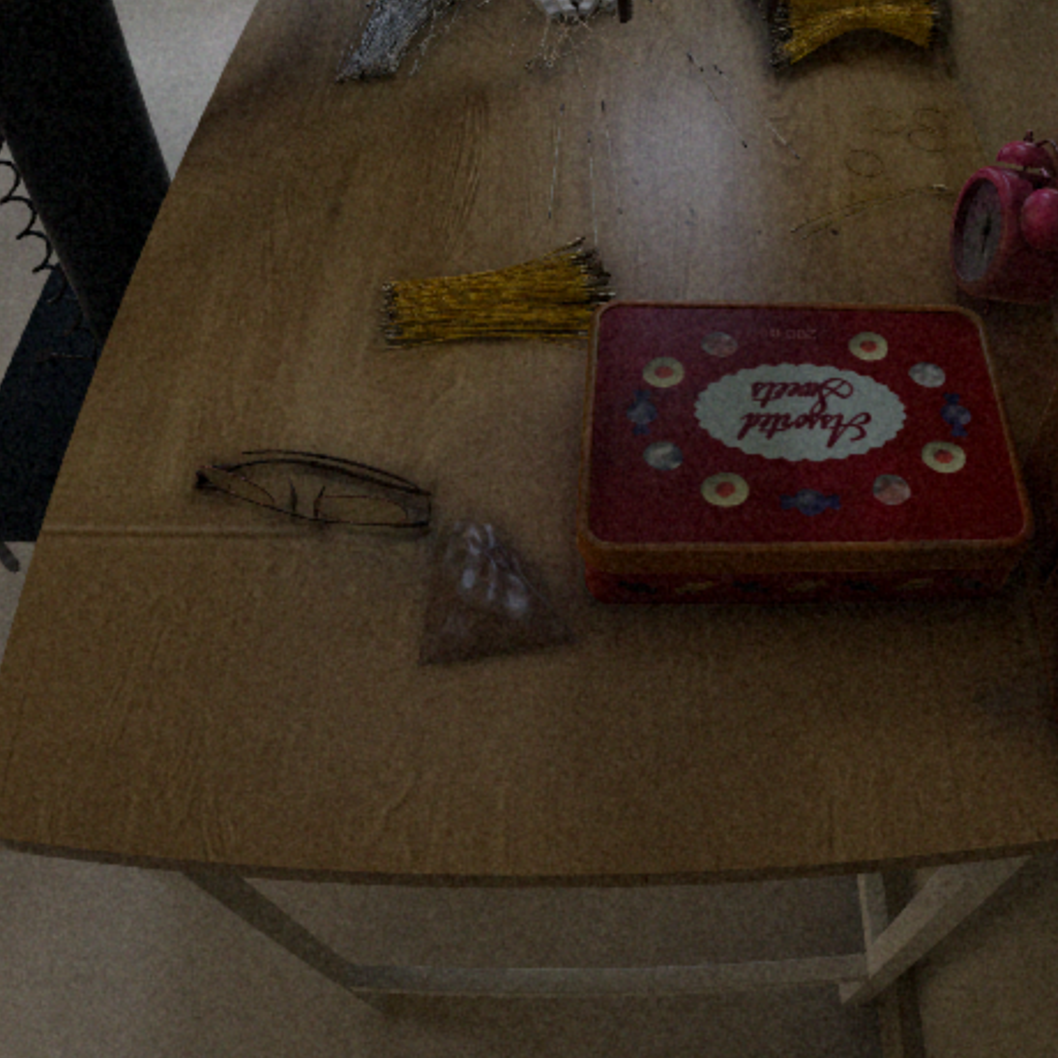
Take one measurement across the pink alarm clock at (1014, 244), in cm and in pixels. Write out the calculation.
Physical size ≈ 9.7 cm
Edge pixels: (1014, 141), (1014, 301)
Apparent size = 301 - 141 = 160 px
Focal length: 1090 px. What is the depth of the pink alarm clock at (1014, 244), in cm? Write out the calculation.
Depth = focal length × physical size / apparent size = 1090 × 9.7 / 160 = 66.1 cm
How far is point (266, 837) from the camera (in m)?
0.44
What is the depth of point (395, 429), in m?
0.60
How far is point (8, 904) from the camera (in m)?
1.05
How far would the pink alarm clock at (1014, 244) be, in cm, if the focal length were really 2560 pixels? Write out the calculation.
Depth = focal length × physical size / apparent size = 2560 × 9.7 / 160 = 155.2 cm
